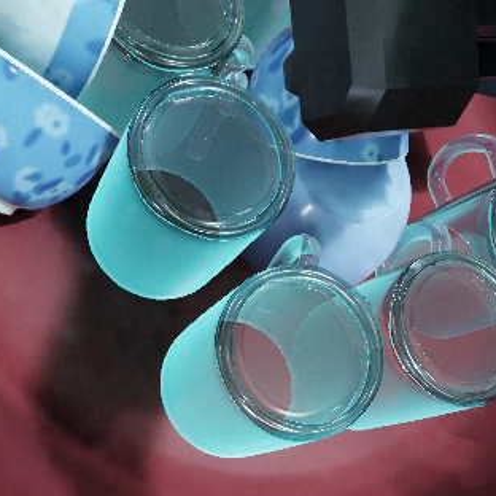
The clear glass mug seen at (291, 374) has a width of 59 mm.
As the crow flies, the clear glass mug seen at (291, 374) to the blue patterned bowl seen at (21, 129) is 123 mm.
